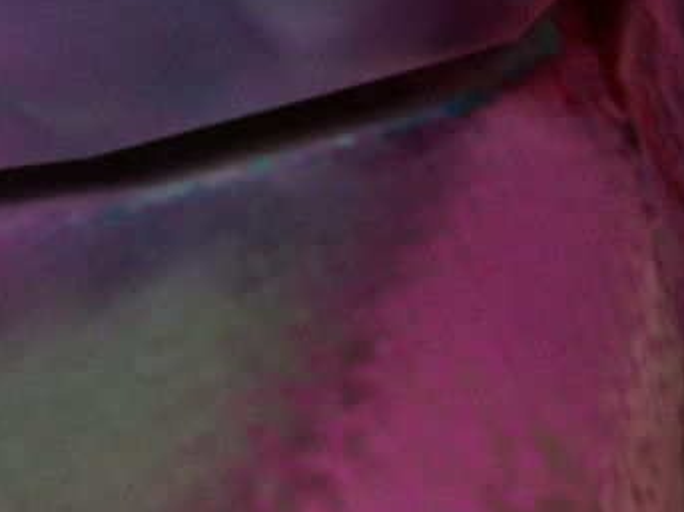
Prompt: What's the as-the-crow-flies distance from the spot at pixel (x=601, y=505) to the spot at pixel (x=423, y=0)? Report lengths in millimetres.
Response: 27 millimetres

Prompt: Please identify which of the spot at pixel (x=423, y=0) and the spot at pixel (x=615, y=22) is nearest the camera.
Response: The spot at pixel (x=423, y=0)

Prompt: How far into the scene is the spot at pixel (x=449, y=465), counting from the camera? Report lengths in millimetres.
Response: 44 millimetres

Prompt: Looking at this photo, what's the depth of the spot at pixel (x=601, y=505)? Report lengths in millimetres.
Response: 48 millimetres

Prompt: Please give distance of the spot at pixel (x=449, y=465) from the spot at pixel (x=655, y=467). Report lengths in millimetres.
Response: 16 millimetres

